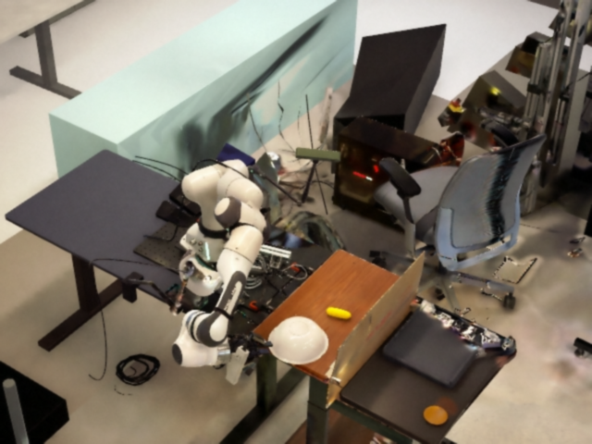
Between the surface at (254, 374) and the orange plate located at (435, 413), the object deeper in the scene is the surface at (254, 374).
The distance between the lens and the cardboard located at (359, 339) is 3.34m.
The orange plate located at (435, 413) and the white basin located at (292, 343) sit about 0.53m from each other.
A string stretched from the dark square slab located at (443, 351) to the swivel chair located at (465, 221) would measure 0.79m.
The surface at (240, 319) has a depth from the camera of 3.58m.
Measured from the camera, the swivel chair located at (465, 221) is 4.14m away.
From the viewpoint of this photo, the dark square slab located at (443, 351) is 3.52m away.
